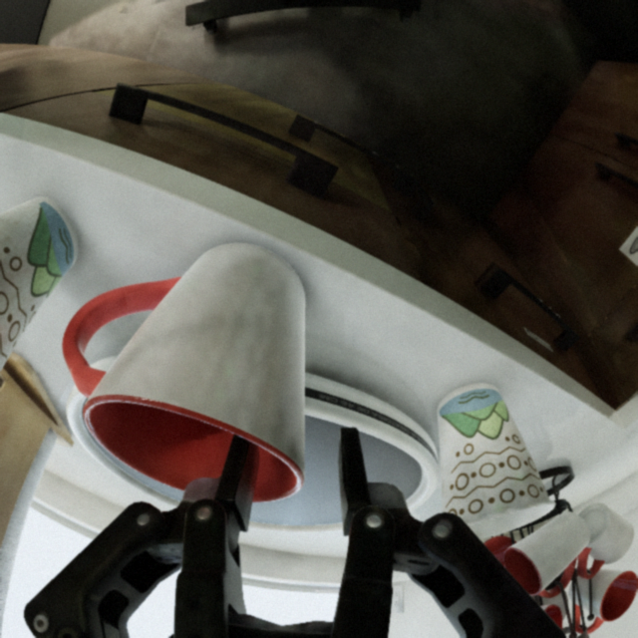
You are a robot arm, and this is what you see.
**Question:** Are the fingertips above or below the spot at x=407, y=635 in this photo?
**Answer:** In the photo, the fingertips are above the spot at x=407, y=635.

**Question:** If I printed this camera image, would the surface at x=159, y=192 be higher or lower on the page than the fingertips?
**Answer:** In the camera image, the surface at x=159, y=192 appears higher than the fingertips.

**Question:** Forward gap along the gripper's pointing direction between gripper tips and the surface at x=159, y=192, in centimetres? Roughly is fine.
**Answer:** 7 cm along the approach axis.

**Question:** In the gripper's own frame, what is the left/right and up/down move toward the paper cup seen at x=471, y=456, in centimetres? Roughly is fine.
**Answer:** 11 cm right and 7 cm down, then it's aligned.

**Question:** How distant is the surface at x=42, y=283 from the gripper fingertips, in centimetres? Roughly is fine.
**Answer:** It measures 17 cm.

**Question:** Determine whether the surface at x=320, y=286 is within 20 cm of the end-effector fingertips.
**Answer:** Yes.

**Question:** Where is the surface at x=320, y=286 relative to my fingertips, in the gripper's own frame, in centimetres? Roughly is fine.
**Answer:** The fingertips will meet the surface at x=320, y=286 after a gripper-frame move of 1 cm right, 4 cm up and 8 cm forward.

